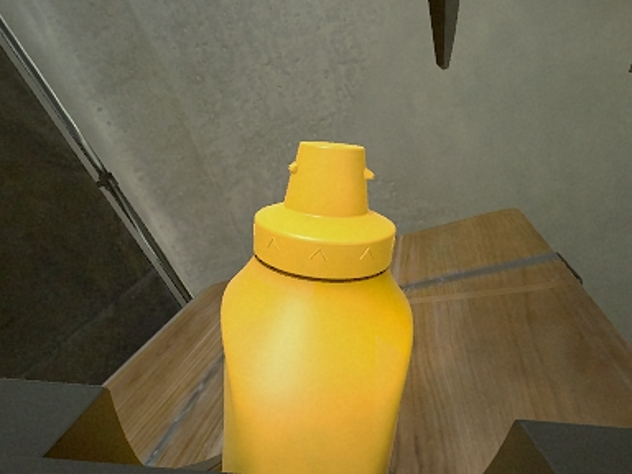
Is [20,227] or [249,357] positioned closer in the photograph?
[249,357]

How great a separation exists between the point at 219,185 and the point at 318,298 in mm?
779

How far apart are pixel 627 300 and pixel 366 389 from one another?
33.15 inches

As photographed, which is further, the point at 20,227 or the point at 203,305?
the point at 203,305

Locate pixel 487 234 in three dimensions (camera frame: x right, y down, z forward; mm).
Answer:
(287, -4, 597)

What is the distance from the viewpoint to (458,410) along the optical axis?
31.0 cm

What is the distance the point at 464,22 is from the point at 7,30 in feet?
2.653

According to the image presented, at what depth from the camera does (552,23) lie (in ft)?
1.817

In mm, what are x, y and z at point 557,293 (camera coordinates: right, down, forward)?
(269, 63, 400)

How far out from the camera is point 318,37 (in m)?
0.647

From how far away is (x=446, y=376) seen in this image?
1.149ft

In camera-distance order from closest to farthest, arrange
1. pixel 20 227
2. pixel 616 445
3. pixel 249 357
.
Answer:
pixel 616 445 → pixel 249 357 → pixel 20 227

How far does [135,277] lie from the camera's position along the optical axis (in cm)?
78.9

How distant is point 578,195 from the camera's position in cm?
63.6

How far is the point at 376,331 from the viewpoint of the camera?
0.089m

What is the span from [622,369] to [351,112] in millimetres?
554

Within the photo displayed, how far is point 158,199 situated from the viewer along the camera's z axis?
2.900ft

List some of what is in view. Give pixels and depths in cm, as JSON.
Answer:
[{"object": "yellow mustard bottle", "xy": [285, 390], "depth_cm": 7.9}]
